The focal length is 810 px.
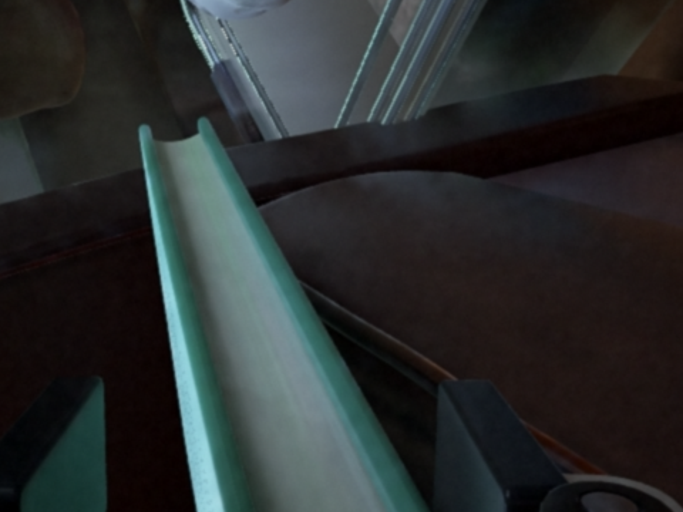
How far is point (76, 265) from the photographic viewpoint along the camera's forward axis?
38.4 cm

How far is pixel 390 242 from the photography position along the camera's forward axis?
1.014 ft

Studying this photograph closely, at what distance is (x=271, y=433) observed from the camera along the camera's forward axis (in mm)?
135

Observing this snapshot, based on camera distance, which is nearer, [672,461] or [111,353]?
[672,461]

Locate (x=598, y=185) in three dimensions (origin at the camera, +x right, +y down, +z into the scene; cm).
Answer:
(14.1, -3.9, 45.6)

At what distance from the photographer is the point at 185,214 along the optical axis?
0.228 metres

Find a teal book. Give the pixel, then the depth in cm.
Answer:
(273, 388), 14.7 cm

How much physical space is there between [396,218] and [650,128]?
29.4cm

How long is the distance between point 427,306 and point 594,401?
0.068m

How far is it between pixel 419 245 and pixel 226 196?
0.297 ft

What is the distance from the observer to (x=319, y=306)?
0.890 ft

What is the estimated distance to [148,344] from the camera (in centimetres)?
41.3

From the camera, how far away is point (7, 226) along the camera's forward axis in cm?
41.6

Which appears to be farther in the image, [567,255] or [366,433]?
[567,255]

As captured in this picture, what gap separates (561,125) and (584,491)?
18.21 inches

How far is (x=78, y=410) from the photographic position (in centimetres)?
10.2

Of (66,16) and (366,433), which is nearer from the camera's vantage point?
(366,433)

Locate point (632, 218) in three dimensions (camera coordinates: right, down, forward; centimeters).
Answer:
(11.5, -1.5, 33.1)
